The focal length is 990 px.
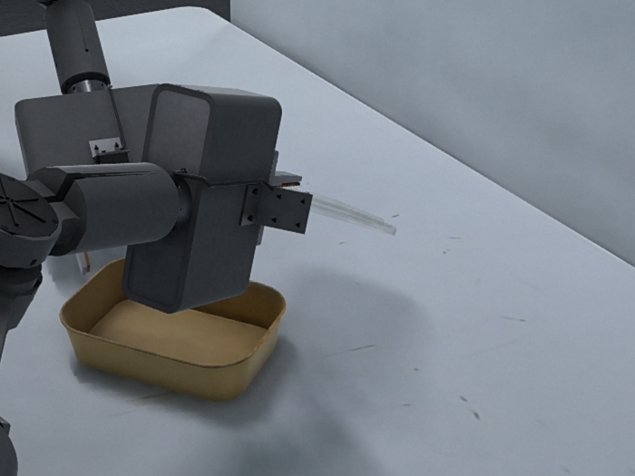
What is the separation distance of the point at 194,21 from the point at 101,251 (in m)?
0.673

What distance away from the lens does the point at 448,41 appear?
3.517ft

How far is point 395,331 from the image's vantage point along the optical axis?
2.699 feet

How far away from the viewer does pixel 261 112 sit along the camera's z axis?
629mm

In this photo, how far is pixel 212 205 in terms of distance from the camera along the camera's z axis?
606mm

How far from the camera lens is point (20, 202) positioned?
0.479 metres

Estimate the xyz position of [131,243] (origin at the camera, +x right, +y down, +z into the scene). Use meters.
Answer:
(-0.105, 0.003, 0.557)

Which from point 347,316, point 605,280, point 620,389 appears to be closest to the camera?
point 620,389

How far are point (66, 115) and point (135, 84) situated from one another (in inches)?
16.29

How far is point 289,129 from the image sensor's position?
1.168m

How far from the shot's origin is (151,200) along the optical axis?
549 millimetres

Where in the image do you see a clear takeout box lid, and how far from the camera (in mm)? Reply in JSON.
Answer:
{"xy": [340, 208], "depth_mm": 719}

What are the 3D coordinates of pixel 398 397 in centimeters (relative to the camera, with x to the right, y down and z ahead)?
(6.1, 12.1, 74.9)

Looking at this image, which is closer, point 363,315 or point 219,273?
point 219,273

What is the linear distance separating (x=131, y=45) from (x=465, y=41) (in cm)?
55.2

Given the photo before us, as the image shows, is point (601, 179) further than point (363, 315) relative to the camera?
Yes

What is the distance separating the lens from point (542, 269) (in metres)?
0.913

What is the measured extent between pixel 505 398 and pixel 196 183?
0.309m
